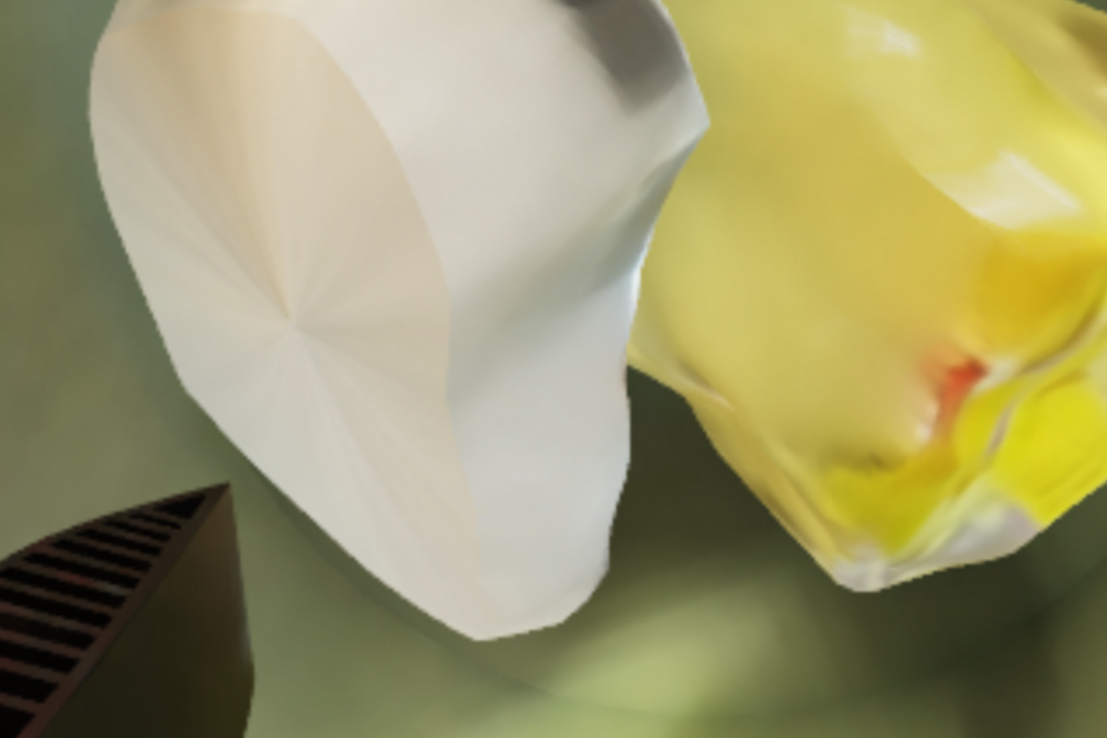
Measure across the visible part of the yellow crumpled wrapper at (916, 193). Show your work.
Actual size ≈ 9.8 cm
Endpoints: (706, 431), (1085, 4)
Apparent size = √((1085 − 706)² + (431 − 4)²) = 571 px
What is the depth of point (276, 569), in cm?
32.6
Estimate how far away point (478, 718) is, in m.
0.34
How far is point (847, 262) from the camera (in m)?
0.25
